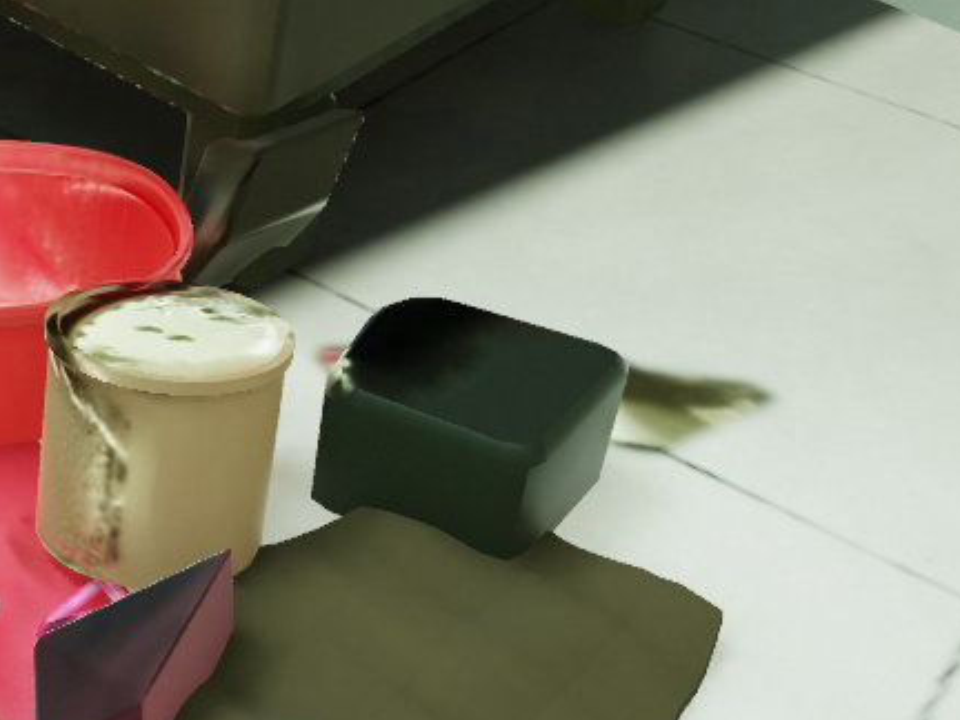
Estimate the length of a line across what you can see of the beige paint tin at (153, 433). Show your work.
Actual size ≈ 8.1 cm
Endpoints: (42, 429), (275, 439)
Apparent size = √((275 - 42)² + (439 - 429)²) = 233 px
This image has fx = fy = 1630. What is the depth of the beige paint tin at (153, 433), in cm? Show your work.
Distance = focal length × actual size / apparent size = 1630 × 8.1 / 233 = 56.7 cm
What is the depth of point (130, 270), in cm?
69.3
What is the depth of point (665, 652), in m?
0.567
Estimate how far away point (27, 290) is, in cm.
70.5
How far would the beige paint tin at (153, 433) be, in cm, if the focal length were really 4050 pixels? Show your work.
Distance = focal length × actual size / apparent size = 4050 × 8.1 / 233 = 140.8 cm
